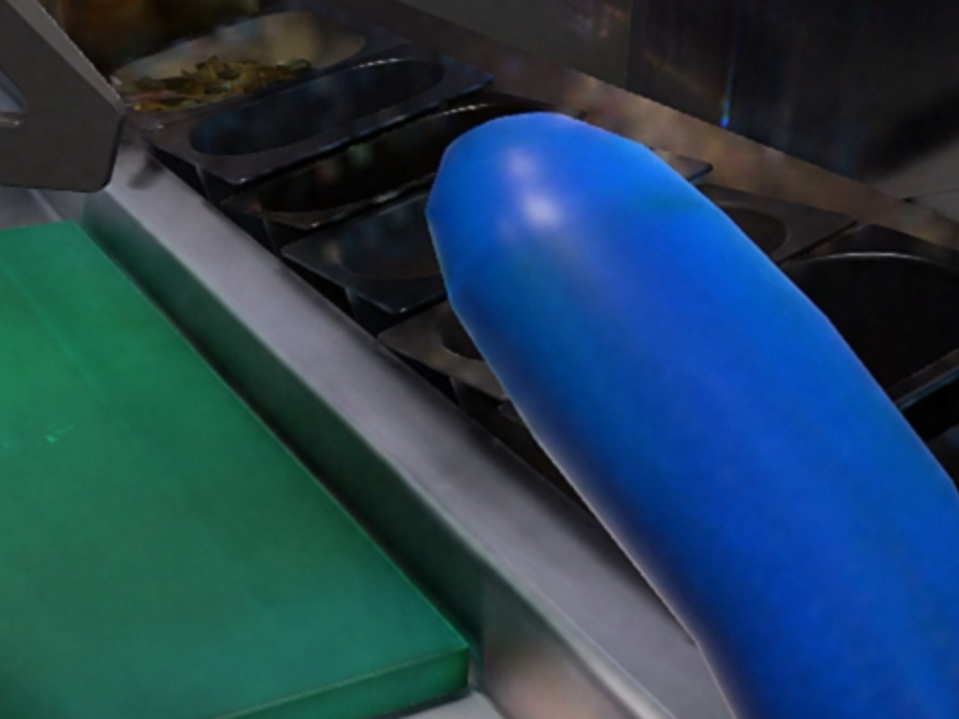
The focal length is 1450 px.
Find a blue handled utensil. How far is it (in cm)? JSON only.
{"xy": [608, 274], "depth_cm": 11.6}
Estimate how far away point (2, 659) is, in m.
0.45
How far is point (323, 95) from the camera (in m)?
0.83
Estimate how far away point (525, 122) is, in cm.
12.4
